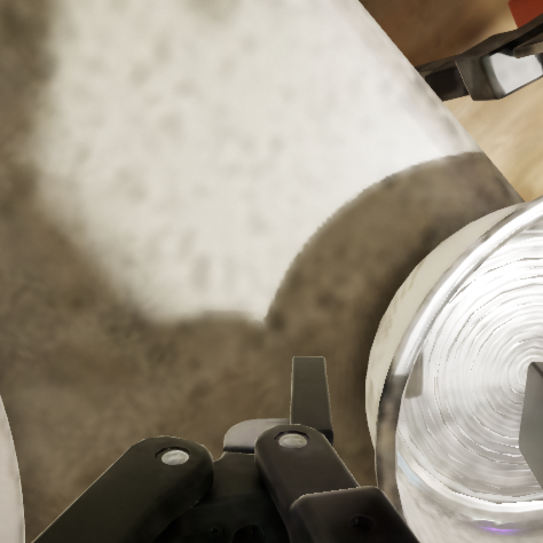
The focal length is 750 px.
Checking: how far is the spot at (128, 42) from my camera right now?
A: 57 cm
B: 26 cm
C: 38 cm
D: 17 cm
D: 17 cm

Check if the spot at (101, 62) is closer to camera than the spot at (529, 319).
A: Yes
B: No
A: Yes

Estimate the camera's range to the spot at (393, 77).
A: 11 cm
B: 30 cm
C: 18 cm
D: 7 cm
C: 18 cm

What is the distance between the camera and the spot at (439, 530)?
A: 19 cm
B: 10 cm
A: 19 cm

At what distance from the camera does the spot at (75, 85) appear?
A: 17 cm
B: 5 cm
C: 9 cm
A: 17 cm

The spot at (529, 319) from the spot at (75, 85), distance?
A: 6 cm
B: 13 cm
B: 13 cm

